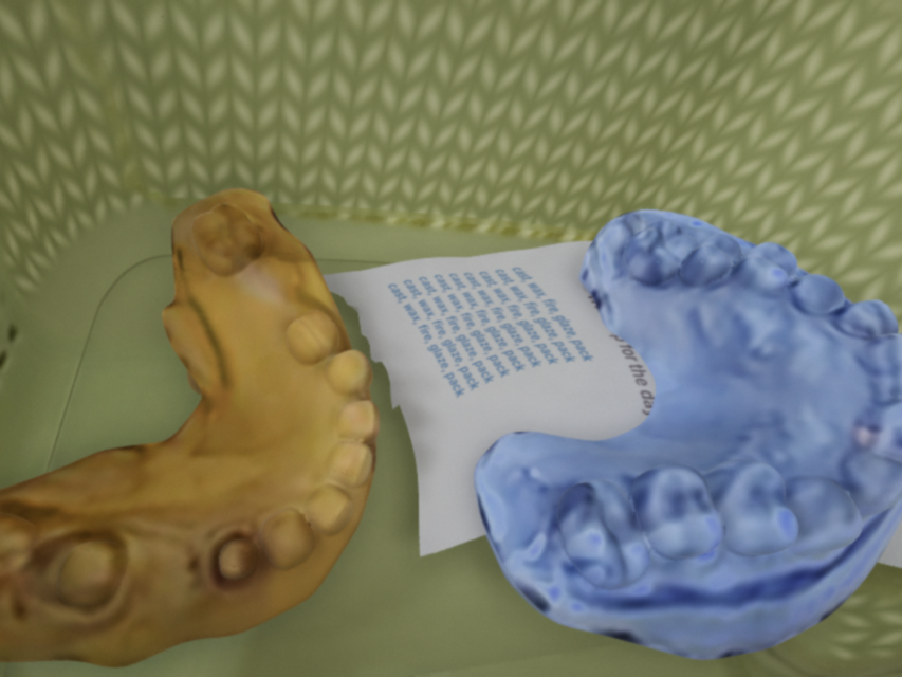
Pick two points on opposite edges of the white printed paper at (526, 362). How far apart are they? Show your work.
True size ≈ 4.2 cm
Opposite edges: (393, 409), (612, 333)
Size in the image = √((612 - 393)² + (409 - 333)²) = 232 px
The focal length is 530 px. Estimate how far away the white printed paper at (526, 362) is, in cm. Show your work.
Distance = focal length × true size / size in the image = 530 × 4.2 / 232 = 9.6 cm
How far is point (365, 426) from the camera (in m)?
0.07
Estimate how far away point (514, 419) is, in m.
0.09
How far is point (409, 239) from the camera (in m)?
0.14
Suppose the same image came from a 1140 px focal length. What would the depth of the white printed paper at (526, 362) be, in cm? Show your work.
Distance = focal length × true size / size in the image = 1140 × 4.2 / 232 = 20.6 cm
